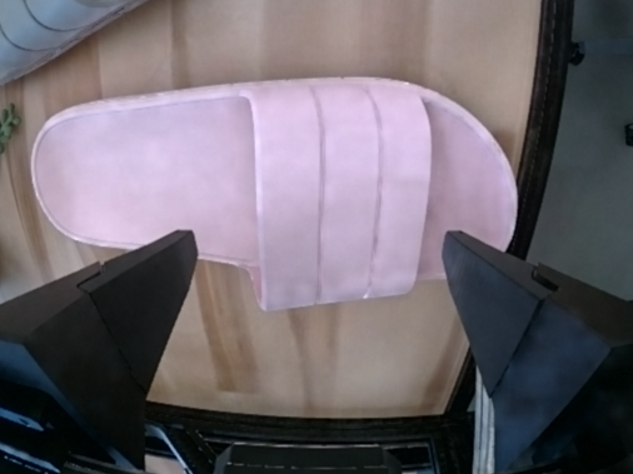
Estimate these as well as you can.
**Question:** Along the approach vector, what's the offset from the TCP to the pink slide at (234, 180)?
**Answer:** 5.8 centimetres

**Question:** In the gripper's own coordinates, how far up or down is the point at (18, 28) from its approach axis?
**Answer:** 7.3 centimetres up

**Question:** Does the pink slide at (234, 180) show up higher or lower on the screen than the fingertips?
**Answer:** higher

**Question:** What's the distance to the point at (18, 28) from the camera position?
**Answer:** 11.7 centimetres

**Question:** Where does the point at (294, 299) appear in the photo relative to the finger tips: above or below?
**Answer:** below

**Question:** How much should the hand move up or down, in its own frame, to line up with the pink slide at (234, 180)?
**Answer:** 1.2 centimetres down

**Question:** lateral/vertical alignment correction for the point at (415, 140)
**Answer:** 3.7 centimetres to the right / 1.6 centimetres up

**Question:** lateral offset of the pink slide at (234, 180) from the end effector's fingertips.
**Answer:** 3.9 centimetres to the left

